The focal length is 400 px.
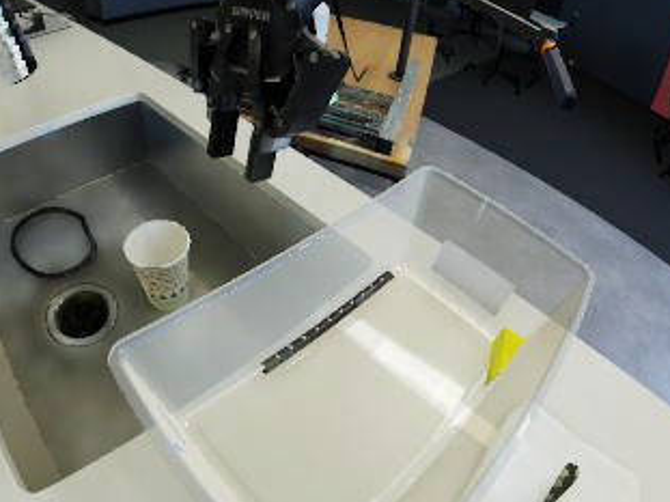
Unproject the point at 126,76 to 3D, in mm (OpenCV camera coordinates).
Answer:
(-424, -352, 692)

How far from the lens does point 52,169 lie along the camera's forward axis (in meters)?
0.602

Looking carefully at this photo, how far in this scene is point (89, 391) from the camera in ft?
1.416

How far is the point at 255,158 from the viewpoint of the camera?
0.257 meters

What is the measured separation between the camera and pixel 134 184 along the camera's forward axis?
714 millimetres

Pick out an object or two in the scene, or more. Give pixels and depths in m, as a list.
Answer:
- clear plastic bin [380,479]: 0.280 m
- paper cup [149,255]: 0.534 m

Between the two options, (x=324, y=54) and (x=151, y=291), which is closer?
(x=324, y=54)

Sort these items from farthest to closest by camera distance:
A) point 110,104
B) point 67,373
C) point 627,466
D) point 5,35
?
point 110,104 > point 67,373 > point 627,466 > point 5,35

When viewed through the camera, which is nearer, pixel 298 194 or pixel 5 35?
pixel 5 35

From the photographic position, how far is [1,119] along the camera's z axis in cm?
52.6

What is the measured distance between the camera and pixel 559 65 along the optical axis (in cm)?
50.3

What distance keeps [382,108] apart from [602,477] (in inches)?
36.34

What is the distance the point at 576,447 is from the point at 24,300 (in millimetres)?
729

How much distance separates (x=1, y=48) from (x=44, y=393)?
1.405 ft

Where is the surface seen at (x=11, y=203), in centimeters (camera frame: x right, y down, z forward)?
(-58.5, -6.7, 56.7)

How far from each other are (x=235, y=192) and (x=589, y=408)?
54.4 cm

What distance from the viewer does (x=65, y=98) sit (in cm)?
60.4

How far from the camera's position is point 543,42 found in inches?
21.87
